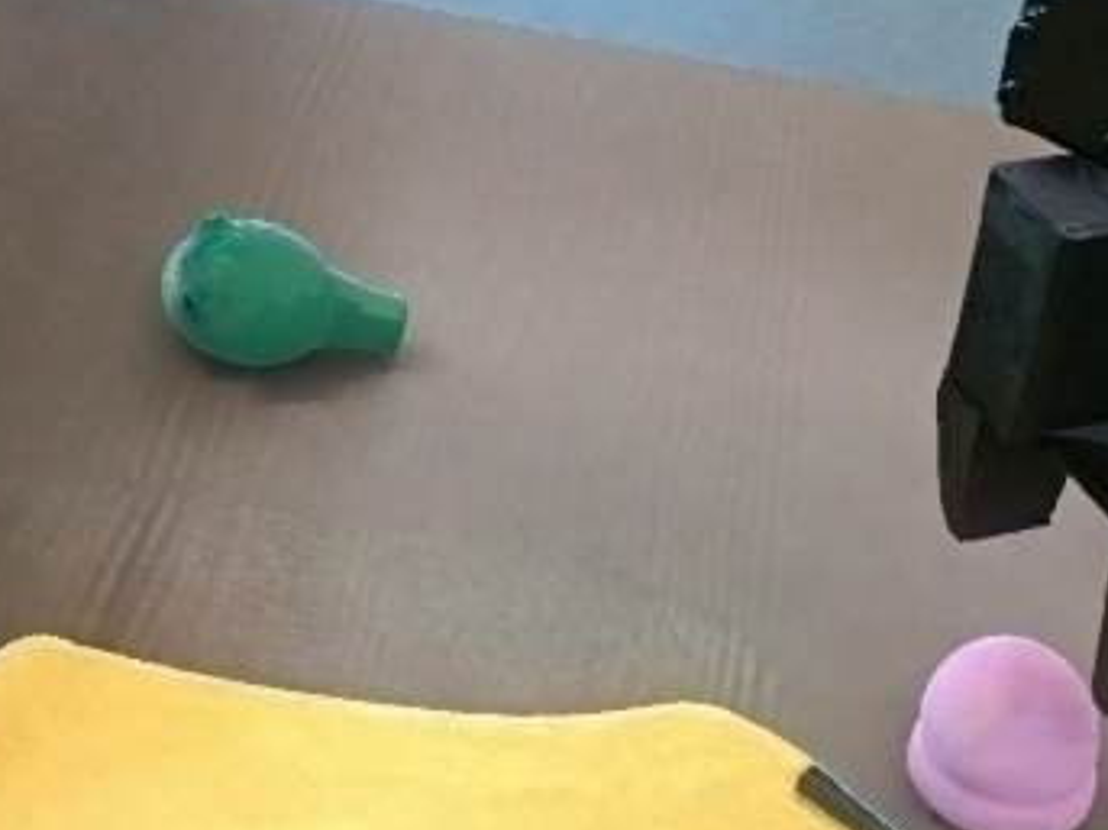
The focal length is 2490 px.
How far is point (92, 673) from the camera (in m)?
0.540
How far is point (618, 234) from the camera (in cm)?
73.1
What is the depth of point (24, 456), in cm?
61.0
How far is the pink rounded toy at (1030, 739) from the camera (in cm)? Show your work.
Real size ≈ 4.2 cm
Edge pixels: (910, 739), (1097, 739)
Size in the image = 1097 - 910 = 187 px
Depth = focal length · real size / size in the image = 2490 · 4.2 / 187 = 55.9 cm
